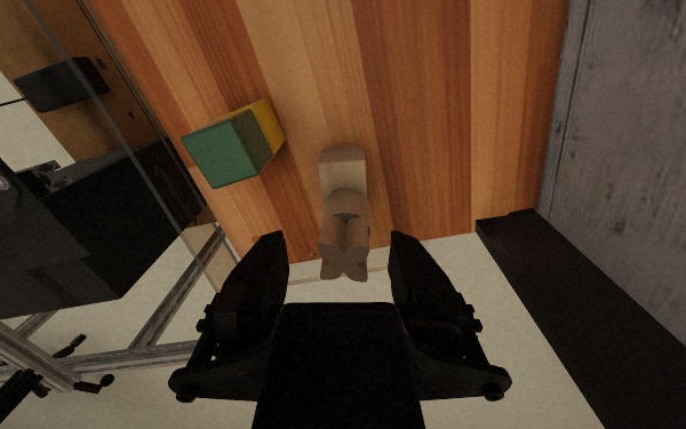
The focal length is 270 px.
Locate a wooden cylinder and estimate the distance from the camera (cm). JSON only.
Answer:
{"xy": [345, 201], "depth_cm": 15.2}

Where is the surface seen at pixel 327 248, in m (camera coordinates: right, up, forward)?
(-0.007, -0.016, 0.124)

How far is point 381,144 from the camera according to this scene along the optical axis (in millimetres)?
183

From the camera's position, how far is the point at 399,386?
47 mm

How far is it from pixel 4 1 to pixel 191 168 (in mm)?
608

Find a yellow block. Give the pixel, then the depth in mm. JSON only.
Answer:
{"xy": [263, 110], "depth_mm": 158}

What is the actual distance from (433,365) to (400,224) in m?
0.150

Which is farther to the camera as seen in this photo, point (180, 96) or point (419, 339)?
point (180, 96)

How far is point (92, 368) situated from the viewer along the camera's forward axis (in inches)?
13.57

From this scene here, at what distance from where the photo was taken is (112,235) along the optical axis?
0.387 meters

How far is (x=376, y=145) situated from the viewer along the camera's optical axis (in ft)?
0.603

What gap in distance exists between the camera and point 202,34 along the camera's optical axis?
153 millimetres

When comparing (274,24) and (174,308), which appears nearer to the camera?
(274,24)

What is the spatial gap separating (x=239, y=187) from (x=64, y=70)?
1.748 ft

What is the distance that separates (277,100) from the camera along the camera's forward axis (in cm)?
17.0

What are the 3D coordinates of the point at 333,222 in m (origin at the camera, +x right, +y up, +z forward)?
(-0.005, -0.004, 0.138)

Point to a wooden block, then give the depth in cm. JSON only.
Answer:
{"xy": [350, 259], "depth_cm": 12.7}

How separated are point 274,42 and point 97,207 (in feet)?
1.272

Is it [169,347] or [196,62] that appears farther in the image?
[169,347]

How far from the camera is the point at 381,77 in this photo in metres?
0.162

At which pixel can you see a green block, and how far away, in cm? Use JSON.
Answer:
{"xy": [249, 152], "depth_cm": 12.8}
